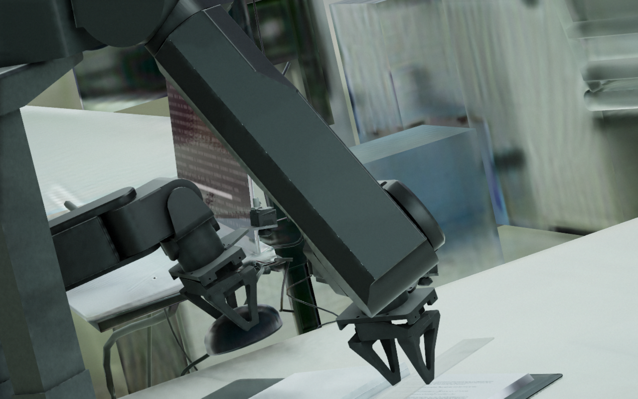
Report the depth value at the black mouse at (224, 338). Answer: About 2.80 m
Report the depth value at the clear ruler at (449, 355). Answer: About 2.73 m
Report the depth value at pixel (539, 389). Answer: About 2.66 m
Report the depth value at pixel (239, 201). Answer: About 3.10 m
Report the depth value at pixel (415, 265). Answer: About 2.27 m
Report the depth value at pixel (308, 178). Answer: About 2.28 m
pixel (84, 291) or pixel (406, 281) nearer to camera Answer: Pixel (406, 281)
